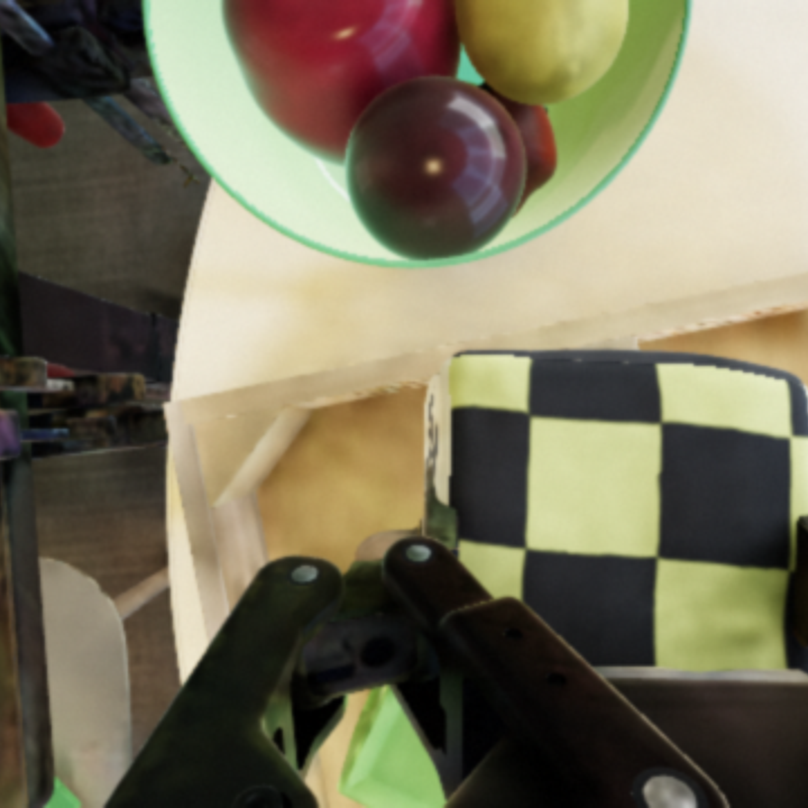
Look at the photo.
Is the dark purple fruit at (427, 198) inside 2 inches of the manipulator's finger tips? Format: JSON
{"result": false}
